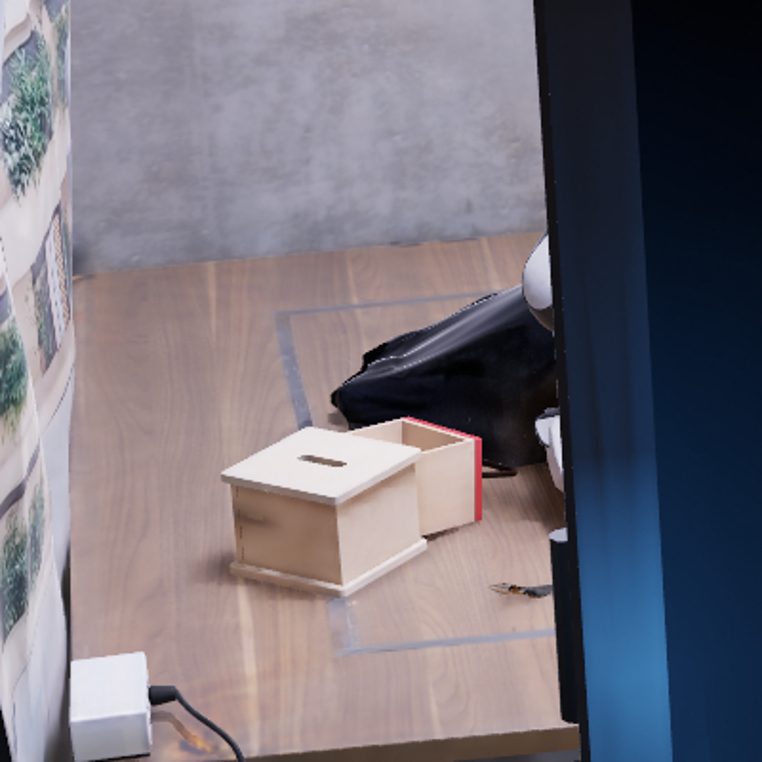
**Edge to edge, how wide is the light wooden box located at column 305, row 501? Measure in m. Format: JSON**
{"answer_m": 0.19}

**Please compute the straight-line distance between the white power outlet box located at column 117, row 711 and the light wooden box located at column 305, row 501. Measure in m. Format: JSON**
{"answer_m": 0.41}

